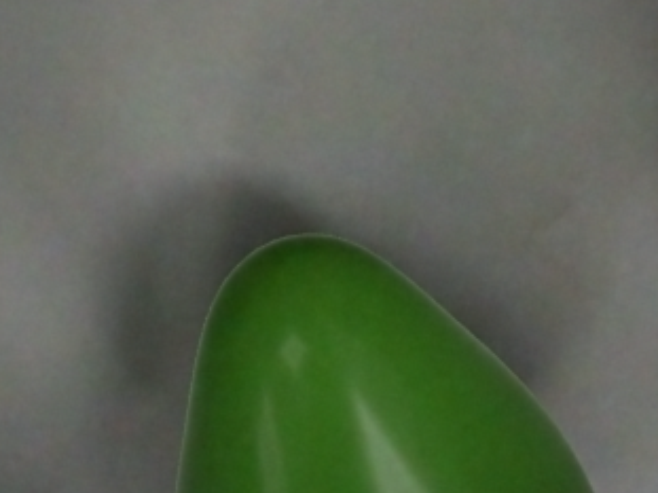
The point at [345, 210] and the green avocado near [424, 479] sit about 4 centimeters from each other.
For the point at [123, 468] versus the green avocado near [424, 479], the deeper object is the point at [123, 468].
The point at [348, 316] appears at a camera distance of 8 centimeters.
The image puts the point at [487, 278] at a depth of 13 centimeters.
The point at [153, 130] and the point at [546, 225] sit about 6 centimeters from each other.
The distance from the camera to the point at [153, 130] is 10 centimeters.
The distance between the lens and the point at [608, 168] is 12 centimeters.
